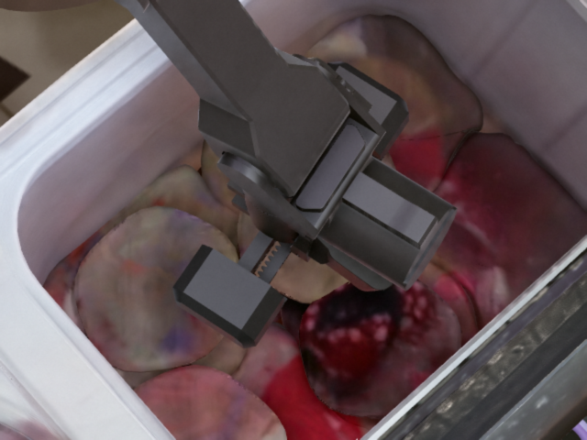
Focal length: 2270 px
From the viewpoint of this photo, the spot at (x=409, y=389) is 5.3 ft away.
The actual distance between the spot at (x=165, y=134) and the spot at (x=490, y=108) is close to 0.9 ft.
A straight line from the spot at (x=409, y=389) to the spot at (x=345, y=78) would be 0.9 ft long.
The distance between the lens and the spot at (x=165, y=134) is 5.0 ft.
